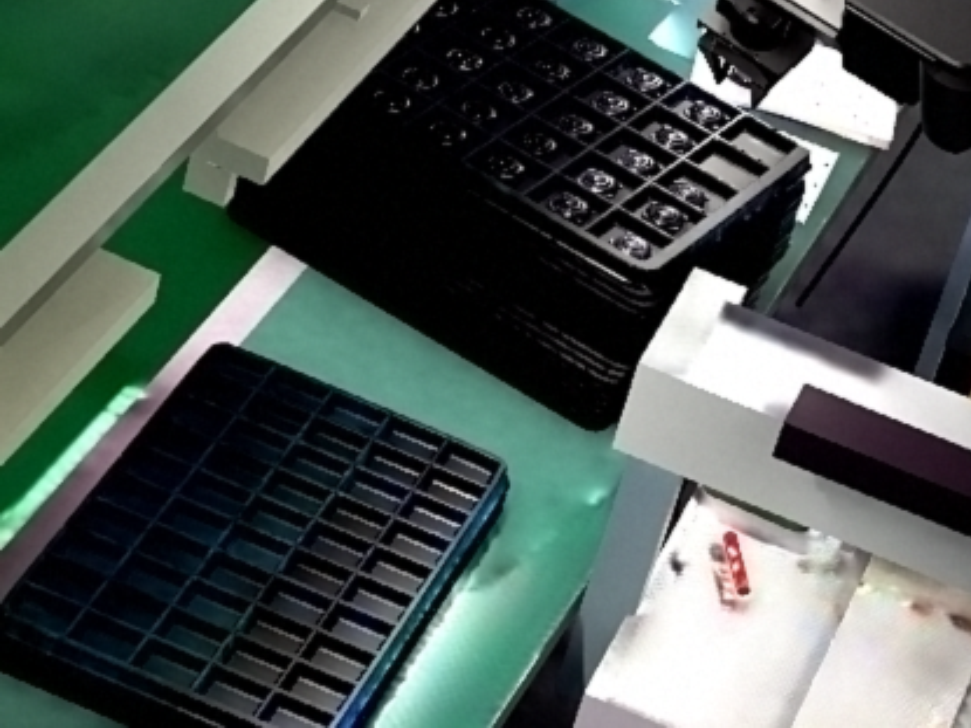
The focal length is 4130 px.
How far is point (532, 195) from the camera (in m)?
4.00
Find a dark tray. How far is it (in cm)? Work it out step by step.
Pixel: (300, 569)
Edges: (98, 480), (420, 618)
Span in pixels = sqrt((420 - 98)^2 + (618 - 480)^2) = 350 px
Actual span ≈ 31.8 cm
Distance from the camera = focal length * actual span / span in pixels = 4130 * 31.8 / 350 = 375.2 cm
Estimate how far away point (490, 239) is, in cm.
400.7
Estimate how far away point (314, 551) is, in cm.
369.4
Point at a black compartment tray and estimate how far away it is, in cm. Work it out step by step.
Pixel: (740, 167)
Edges: (413, 42), (736, 226)
Span in pixels = sqrt((736 - 413)^2 + (226 - 42)^2) = 372 px
Actual span ≈ 39.1 cm
Distance from the camera = focal length * actual span / span in pixels = 4130 * 39.1 / 372 = 434.1 cm
